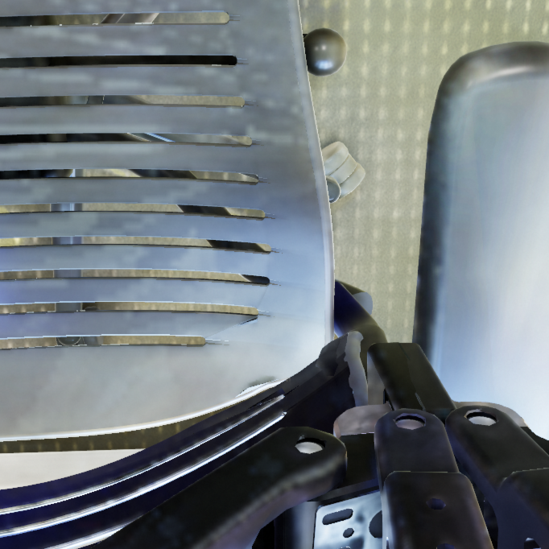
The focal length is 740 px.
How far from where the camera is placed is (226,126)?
0.47 metres

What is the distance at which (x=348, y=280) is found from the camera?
103.1 centimetres

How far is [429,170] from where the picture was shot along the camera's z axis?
0.22 metres

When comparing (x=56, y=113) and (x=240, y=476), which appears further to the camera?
(x=56, y=113)

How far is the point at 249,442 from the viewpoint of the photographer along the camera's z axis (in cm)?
37.9

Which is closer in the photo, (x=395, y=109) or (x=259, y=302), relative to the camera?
(x=259, y=302)

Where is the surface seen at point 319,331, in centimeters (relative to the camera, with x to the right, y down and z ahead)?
(3.1, 3.9, 51.1)

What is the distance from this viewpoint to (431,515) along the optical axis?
0.307ft

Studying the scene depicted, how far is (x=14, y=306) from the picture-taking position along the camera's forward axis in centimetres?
101.5

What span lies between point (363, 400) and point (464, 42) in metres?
0.70

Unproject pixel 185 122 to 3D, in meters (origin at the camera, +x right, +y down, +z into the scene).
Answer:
(-0.058, -0.100, 0.478)

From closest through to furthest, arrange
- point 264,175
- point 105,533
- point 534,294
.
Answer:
point 534,294
point 105,533
point 264,175

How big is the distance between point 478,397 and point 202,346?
306 mm

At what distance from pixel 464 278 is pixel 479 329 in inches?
0.78

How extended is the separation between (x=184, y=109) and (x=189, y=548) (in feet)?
1.33

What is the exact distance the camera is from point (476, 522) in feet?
0.30

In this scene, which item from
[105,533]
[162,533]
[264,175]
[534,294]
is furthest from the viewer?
[264,175]

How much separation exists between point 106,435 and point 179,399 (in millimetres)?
608

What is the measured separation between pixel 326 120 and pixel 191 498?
87.3 centimetres

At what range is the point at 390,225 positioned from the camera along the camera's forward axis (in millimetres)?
1004

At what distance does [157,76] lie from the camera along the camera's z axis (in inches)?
18.38

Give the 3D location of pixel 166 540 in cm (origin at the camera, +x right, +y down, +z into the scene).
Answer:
(-1.4, 3.4, 9.7)

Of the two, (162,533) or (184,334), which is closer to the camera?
(162,533)
